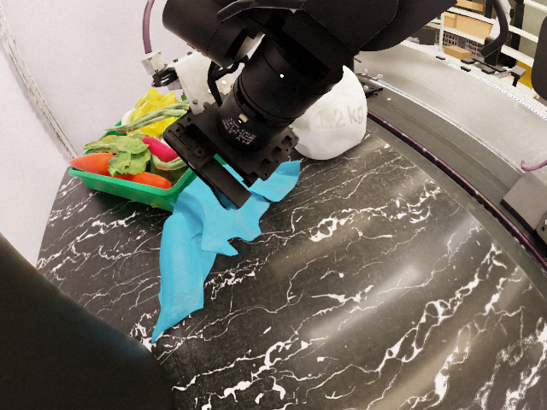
In this image, the depth of the green basket seen at x=187, y=178 is roughly 30.4 centimeters.
Straight-line distance, the green basket seen at x=187, y=178 to the green vegetable seen at x=128, y=161: 13.3 centimeters.
The estimated depth of the green vegetable seen at x=128, y=161 from the camera is 34.8 centimeters.
The z-distance from the camera to the spot at pixel x=64, y=199 is 46.9 centimeters.
Between the spot at pixel x=157, y=13 and the spot at pixel x=464, y=399, the nearer to the camera turns out to be the spot at pixel x=464, y=399.
